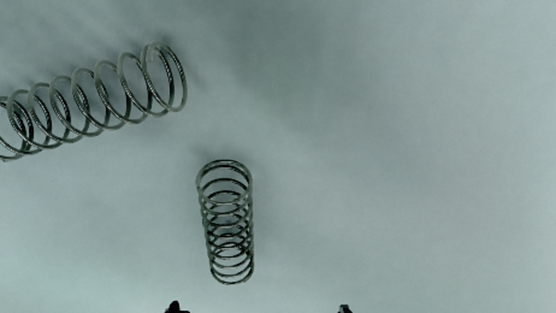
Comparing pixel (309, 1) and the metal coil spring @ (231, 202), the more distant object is the metal coil spring @ (231, 202).
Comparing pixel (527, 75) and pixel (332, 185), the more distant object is pixel (332, 185).
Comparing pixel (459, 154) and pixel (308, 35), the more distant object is pixel (459, 154).
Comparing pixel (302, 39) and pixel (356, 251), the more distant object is pixel (356, 251).
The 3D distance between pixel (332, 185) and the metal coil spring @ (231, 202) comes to 3.5cm.
